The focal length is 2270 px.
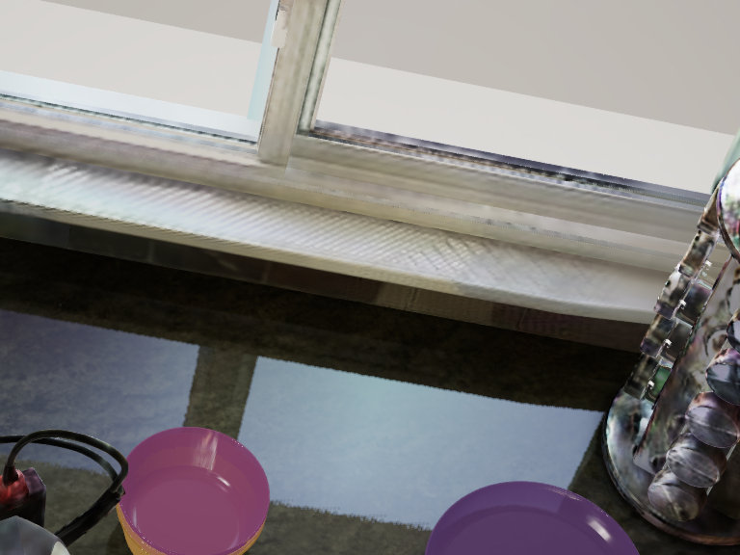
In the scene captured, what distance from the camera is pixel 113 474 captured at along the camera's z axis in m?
1.416

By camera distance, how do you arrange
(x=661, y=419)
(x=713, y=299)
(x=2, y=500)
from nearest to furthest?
(x=2, y=500) < (x=713, y=299) < (x=661, y=419)

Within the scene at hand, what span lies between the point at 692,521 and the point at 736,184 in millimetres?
334

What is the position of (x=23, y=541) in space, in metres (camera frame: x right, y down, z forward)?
(-0.199, 0.151, 1.302)

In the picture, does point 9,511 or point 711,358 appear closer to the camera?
point 9,511

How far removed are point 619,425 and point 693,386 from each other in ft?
0.484

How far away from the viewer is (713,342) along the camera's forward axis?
69.28 inches

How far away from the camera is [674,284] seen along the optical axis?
5.934 feet

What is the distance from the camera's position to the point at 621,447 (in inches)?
75.92

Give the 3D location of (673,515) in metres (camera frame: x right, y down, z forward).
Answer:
(0.248, 0.195, 1.860)

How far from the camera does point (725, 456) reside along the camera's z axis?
1797 millimetres

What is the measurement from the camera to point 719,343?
1.757 m

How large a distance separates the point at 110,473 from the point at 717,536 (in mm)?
664

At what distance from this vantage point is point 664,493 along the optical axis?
1.846 metres

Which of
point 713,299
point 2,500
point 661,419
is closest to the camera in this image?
point 2,500

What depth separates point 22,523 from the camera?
1.322 meters

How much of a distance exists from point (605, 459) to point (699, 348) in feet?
0.639

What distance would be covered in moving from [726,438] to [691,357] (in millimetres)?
71

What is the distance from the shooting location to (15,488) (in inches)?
55.91

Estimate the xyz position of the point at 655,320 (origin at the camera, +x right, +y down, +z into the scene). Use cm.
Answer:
(23.3, 3.5, 185.4)

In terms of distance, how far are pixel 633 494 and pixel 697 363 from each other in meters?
0.168

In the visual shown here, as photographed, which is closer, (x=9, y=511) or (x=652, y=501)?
(x=9, y=511)
